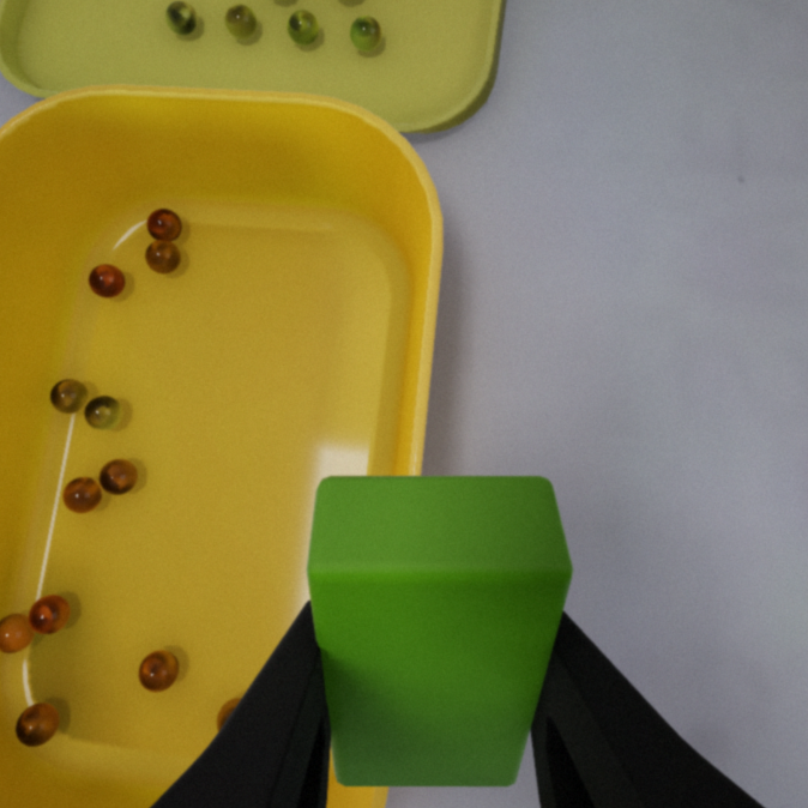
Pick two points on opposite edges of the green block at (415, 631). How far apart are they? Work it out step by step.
Physical size: about 2.8 cm
Edge pixels: (315, 631), (557, 631)
Size in pixels = 557 - 315 = 242 px
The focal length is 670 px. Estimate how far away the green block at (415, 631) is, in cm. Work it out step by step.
Depth = focal length * physical size / size in pixels = 670 * 2.8 / 242 = 7.8 cm
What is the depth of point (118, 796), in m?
0.215
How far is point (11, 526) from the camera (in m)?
0.236
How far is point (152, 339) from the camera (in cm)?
25.8
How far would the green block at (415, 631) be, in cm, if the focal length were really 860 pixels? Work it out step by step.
Depth = focal length * physical size / size in pixels = 860 * 2.8 / 242 = 10.0 cm
